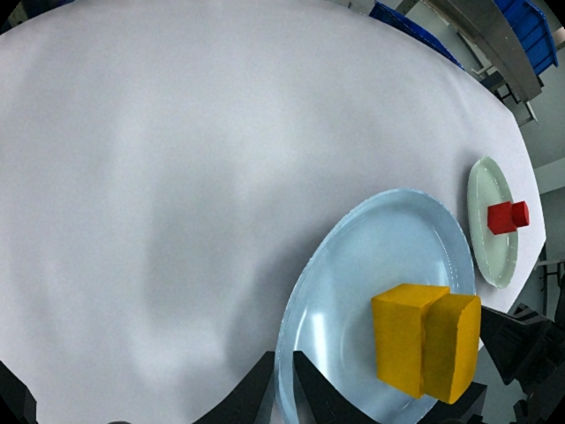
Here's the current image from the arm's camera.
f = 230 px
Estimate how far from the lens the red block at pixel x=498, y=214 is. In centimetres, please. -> 20.6
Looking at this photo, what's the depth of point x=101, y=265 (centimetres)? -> 9.9
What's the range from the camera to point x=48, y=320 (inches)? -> 3.1
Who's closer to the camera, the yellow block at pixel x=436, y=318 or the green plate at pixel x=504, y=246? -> yellow block
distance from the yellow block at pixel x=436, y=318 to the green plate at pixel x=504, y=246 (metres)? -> 0.310
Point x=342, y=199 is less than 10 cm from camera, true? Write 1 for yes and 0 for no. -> 0
